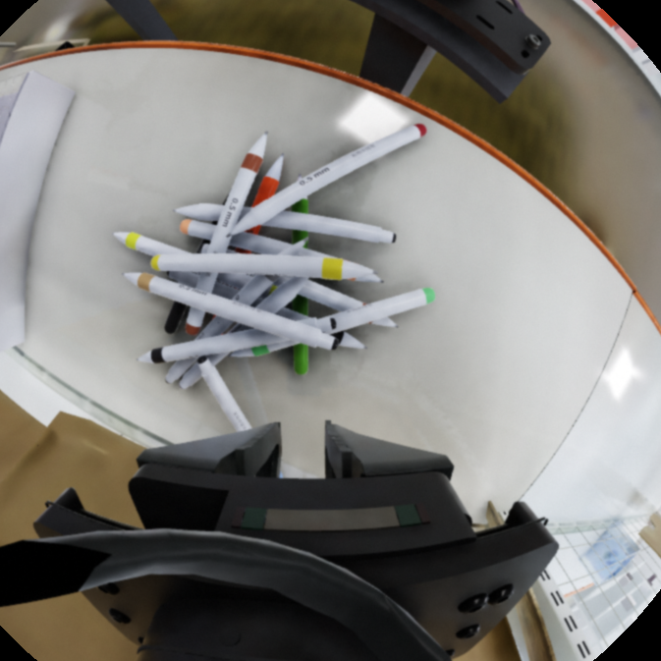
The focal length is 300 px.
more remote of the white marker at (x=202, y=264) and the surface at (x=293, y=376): The surface at (x=293, y=376)
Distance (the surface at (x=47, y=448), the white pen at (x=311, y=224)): 22.6 centimeters
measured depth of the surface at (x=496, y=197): 17.3 centimeters
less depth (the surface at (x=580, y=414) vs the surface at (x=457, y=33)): The surface at (x=457, y=33)
